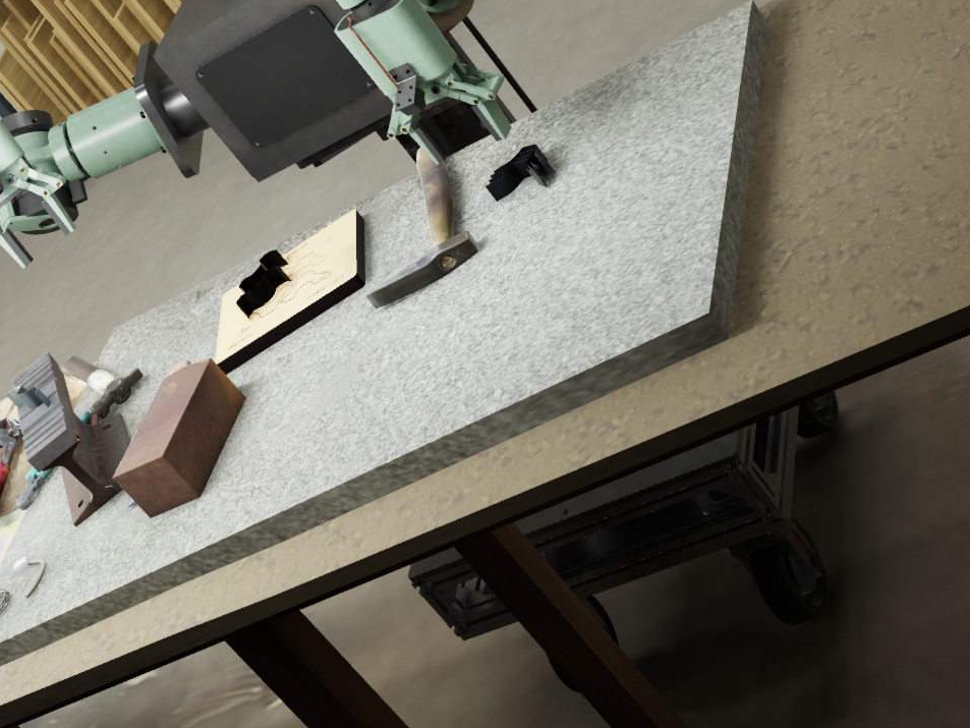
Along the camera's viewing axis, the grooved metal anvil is 2.3 meters out.
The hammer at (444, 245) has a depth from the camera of 2.3 meters.
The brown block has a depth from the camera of 2.3 meters.
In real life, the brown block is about 0.2 meters long.
